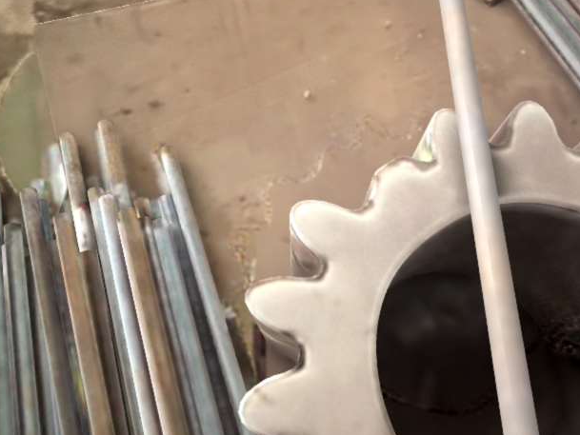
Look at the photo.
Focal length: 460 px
Question: What's the distance to the steel rod @ x=97, y=400 from the camera position?
Answer: 25 centimetres from the camera.

Question: Please tell me the depth of the long grey rod @ x=488, y=254 as seen from the camera.
Answer: Around 17 centimetres.

Question: need distance the large gear @ x=324, y=317 to the long grey rod @ x=488, y=254
Answer: About 7 centimetres apart.

Question: Check whether the distance from the camera to the large gear @ x=324, y=317 is below 29 centimetres.
Answer: Yes.

